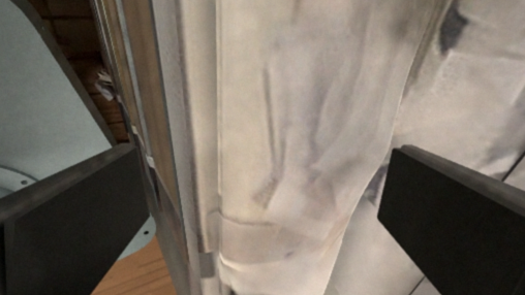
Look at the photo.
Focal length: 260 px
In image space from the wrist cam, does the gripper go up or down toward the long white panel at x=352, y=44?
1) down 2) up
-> 2) up
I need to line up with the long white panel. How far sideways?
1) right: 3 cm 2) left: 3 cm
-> 1) right: 3 cm
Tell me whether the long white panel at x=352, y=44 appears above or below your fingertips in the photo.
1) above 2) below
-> 1) above
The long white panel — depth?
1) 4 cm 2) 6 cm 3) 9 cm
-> 3) 9 cm
